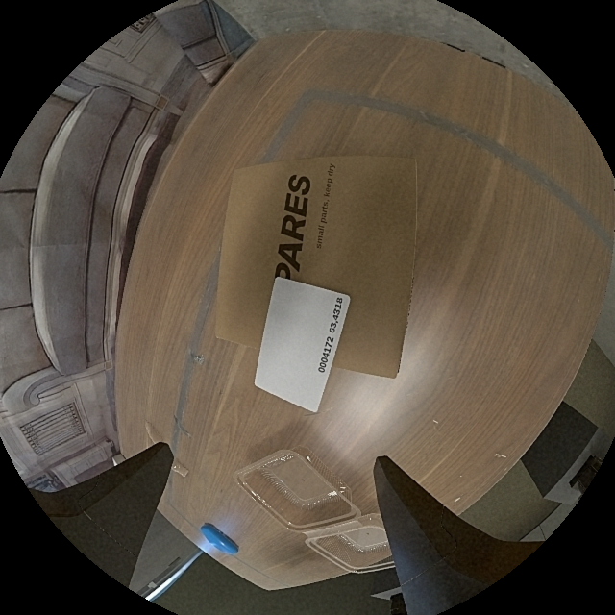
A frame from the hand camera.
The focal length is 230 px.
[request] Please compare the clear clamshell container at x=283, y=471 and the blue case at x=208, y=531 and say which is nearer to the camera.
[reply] The clear clamshell container.
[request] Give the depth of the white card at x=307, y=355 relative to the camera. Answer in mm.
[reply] 153 mm.
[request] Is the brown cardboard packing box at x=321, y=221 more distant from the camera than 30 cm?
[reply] No.
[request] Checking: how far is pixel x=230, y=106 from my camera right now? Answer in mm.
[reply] 277 mm.
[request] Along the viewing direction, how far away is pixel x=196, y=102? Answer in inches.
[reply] 11.8 in.
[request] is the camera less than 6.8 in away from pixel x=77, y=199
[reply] No.
